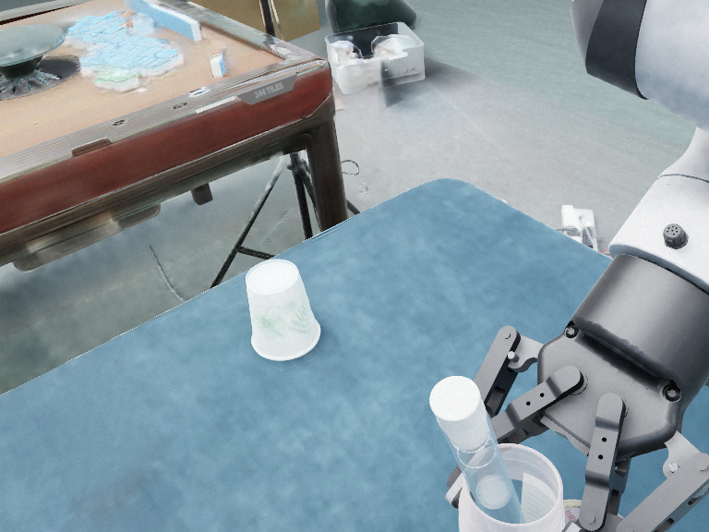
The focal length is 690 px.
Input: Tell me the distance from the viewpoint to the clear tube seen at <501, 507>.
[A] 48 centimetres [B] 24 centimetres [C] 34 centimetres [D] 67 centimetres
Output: [C] 34 centimetres
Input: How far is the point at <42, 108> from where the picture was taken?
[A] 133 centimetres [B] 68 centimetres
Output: [A] 133 centimetres
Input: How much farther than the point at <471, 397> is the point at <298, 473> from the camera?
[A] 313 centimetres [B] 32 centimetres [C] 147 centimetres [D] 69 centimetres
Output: [B] 32 centimetres
